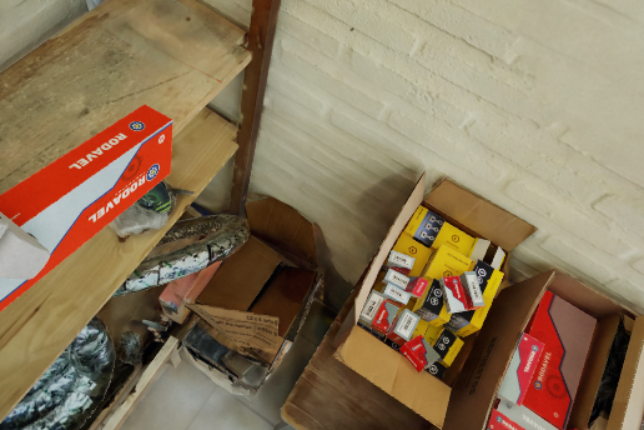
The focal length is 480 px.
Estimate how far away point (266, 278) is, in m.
1.58
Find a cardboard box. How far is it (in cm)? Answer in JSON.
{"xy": [400, 381], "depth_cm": 90.9}
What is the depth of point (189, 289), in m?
1.71
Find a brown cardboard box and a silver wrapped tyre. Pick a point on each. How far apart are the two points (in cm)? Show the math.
Brown cardboard box: at (229, 344), depth ≈ 161.7 cm
Silver wrapped tyre: at (219, 234), depth ≈ 142.3 cm
Gap across the image ≈ 38.6 cm
Depth gap = 161.7 - 142.3 = 19.4 cm
Distance = √(gap across the image² + depth gap²) = √(38.6² + 19.4²) = 43.2 cm
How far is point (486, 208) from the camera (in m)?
1.04
